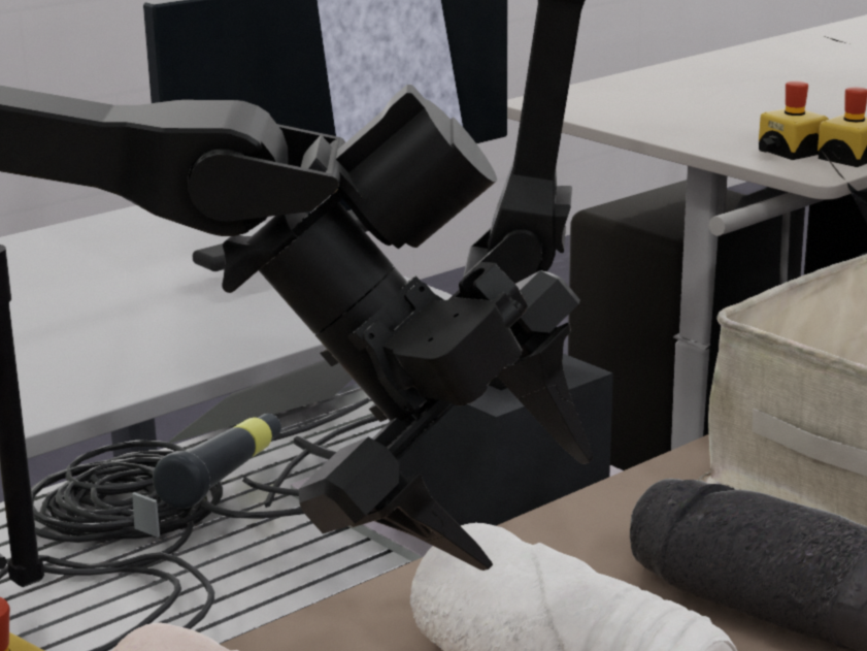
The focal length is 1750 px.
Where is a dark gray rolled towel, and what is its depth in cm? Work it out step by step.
Position in the image: (707, 538)
Edge pixels: (765, 620), (806, 506)
Size in pixels = √((806 − 765)² + (620 − 506)²) = 121 px
Real size ≈ 7.9 cm
Distance from the camera = focal length × real size / size in pixels = 1750 × 7.9 / 121 = 114.3 cm
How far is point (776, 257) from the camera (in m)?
2.713
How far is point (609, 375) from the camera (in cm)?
154.2
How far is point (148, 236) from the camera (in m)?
2.363
